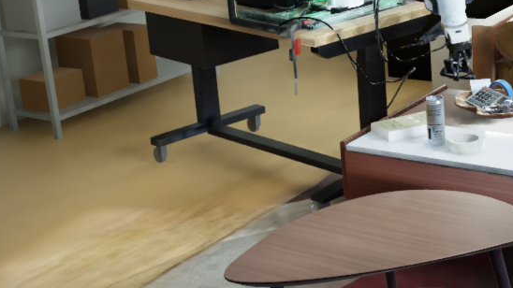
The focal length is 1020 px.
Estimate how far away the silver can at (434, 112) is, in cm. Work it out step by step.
Actual size ≈ 16.3 cm
Edges: (434, 95), (436, 146)
Apparent size = sqrt((436 - 434)^2 + (146 - 95)^2) = 51 px
Distance from the camera = focal length * actual size / apparent size = 1020 * 16.3 / 51 = 326.0 cm
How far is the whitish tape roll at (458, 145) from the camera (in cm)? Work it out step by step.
Actual size ≈ 11.4 cm
Edges: (447, 143), (484, 143)
Apparent size = 484 - 447 = 37 px
Distance from the camera = focal length * actual size / apparent size = 1020 * 11.4 / 37 = 314.3 cm
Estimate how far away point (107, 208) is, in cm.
409.8
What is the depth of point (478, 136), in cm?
318.7
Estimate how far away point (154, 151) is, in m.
4.564
